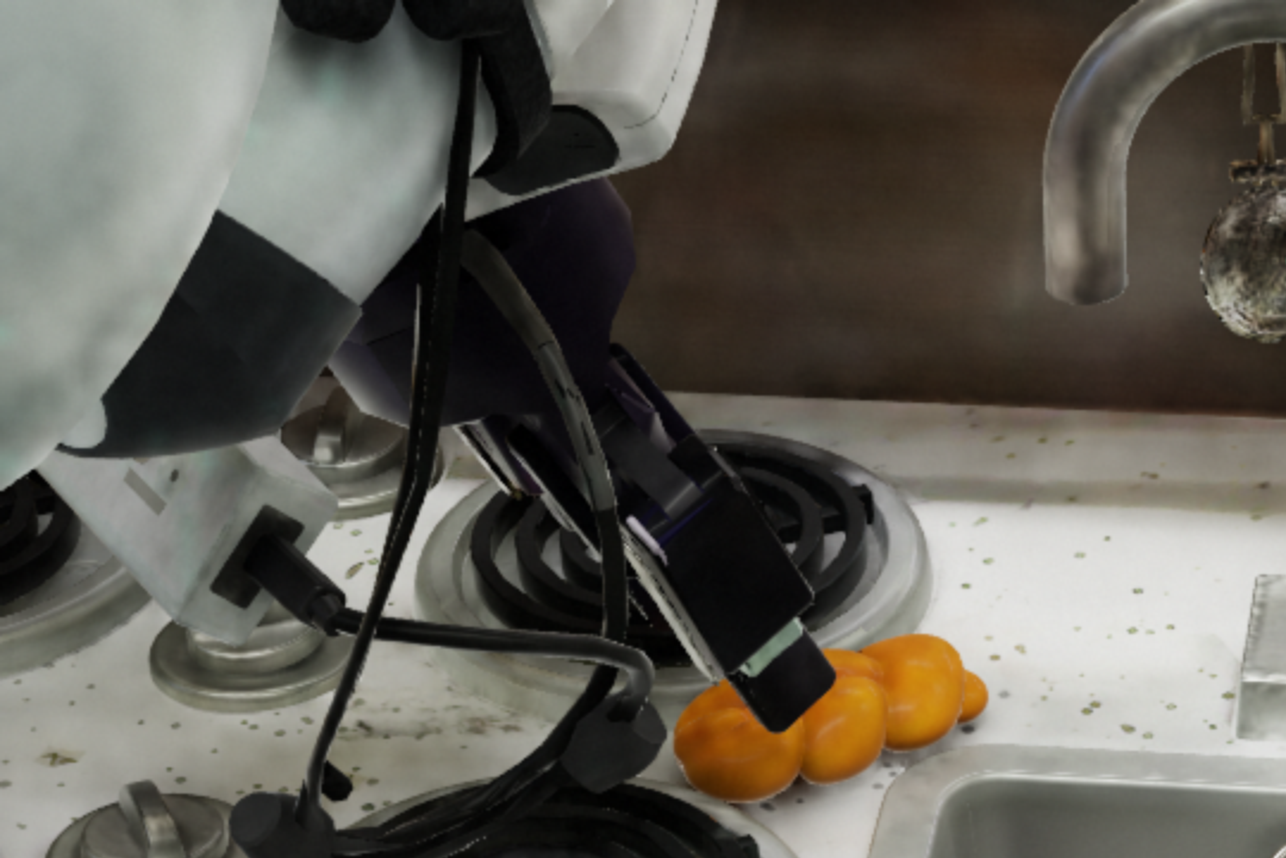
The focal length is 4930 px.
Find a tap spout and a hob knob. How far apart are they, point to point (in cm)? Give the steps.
Tap spout: pixel (1084, 215), depth ≈ 115.1 cm
Hob knob: pixel (127, 842), depth ≈ 118.3 cm
Difference across the image ≈ 27.1 cm
Depth difference = 118.3 − 115.1 = 3.2 cm
Distance = √(difference across the image² + depth difference²) = √(27.1² + 3.2²) = 27.3 cm
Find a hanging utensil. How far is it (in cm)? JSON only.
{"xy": [1253, 256], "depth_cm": 126.9}
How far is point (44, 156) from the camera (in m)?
0.328
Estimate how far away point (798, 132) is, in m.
1.325
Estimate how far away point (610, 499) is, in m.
1.020
